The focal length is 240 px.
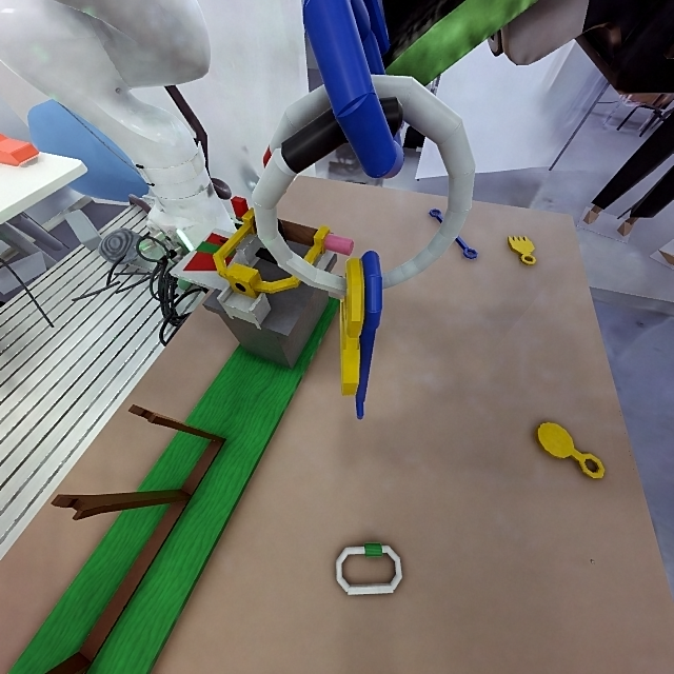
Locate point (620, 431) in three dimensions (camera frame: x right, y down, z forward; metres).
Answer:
(0.329, 0.109, 0.281)

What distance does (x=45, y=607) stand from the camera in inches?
8.46

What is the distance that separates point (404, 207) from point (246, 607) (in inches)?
24.51

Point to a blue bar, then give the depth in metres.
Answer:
(355, 106), 0.026 metres

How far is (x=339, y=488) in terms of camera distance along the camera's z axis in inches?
10.11

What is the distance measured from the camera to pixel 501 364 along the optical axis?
32.5cm

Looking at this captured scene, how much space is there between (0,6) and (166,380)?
44.0 cm

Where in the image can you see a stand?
(115, 615)

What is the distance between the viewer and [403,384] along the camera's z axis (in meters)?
0.313

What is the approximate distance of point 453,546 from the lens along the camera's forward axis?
23.2 centimetres

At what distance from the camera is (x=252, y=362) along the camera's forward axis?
32.0cm

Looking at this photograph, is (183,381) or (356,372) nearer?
(356,372)

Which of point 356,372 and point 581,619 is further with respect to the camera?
point 581,619

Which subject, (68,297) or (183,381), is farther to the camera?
(68,297)

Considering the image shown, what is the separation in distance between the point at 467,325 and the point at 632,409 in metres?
1.468

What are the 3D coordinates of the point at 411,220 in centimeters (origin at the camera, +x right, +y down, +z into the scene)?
(14.7, -23.1, 48.2)

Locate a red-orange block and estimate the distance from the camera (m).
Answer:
(22, 154), 0.639 m

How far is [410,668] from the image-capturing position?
195 millimetres

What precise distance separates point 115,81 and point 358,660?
702mm

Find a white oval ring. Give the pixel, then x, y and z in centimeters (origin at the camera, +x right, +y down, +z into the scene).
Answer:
[376,588], at (3.5, 22.1, 21.4)

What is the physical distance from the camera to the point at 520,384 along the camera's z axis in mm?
311
